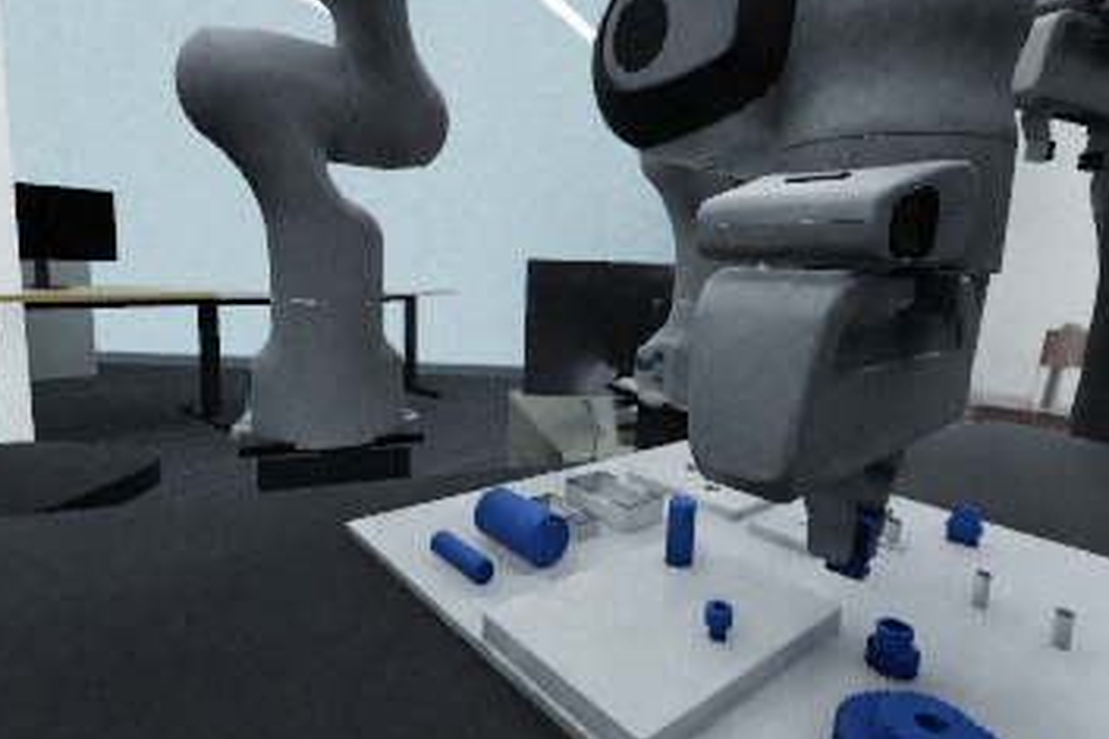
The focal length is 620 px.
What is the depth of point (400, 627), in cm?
31.9
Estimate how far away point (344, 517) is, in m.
0.45
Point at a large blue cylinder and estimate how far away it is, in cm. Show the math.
Position in the image: (516, 517)
Endpoints: (481, 499), (565, 552)
Size in pixels = sqrt((565 - 481)**2 + (552 - 499)**2) = 99 px
Physical size ~ 6.3 cm
Depth = focal length * physical size / size in pixels = 620 * 6.3 / 99 = 39.5 cm
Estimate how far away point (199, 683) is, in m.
0.27
